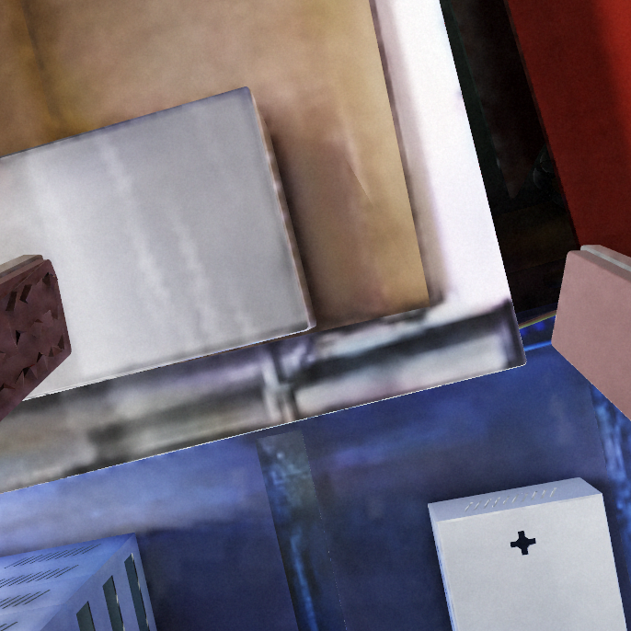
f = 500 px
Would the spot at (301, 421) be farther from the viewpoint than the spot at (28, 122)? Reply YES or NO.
YES
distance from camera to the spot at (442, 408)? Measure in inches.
Estimated at 11.9 inches.
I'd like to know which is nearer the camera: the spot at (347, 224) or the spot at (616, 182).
Going with the spot at (347, 224).
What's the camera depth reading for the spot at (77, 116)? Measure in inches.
It's about 7.7 inches away.
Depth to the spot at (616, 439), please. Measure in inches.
About 11.7 inches.
